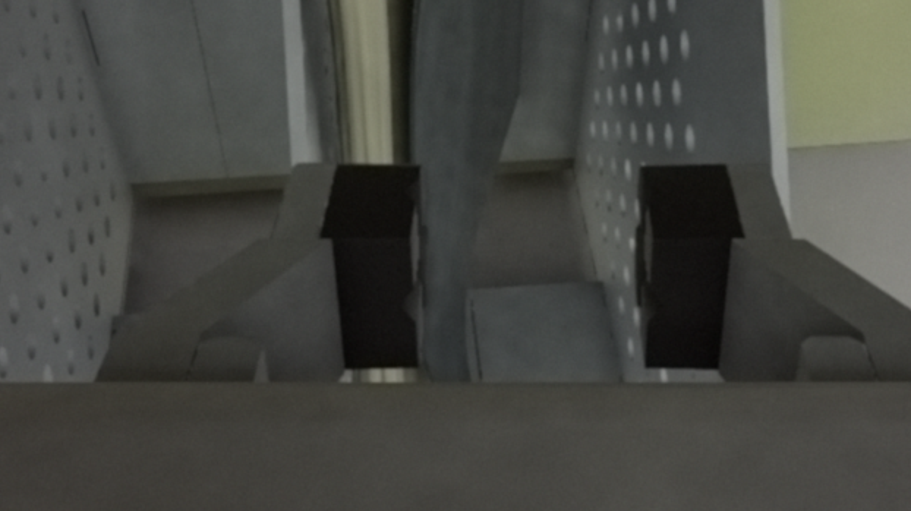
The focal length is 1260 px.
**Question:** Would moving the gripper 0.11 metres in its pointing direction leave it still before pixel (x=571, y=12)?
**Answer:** yep

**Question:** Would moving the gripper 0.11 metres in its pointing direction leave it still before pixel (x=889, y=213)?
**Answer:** yep

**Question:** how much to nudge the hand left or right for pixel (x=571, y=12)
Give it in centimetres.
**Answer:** 1.3 centimetres right to line up with pixel (x=571, y=12).

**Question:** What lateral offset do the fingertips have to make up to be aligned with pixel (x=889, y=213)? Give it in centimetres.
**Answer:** Just about 13.5 centimetres right.

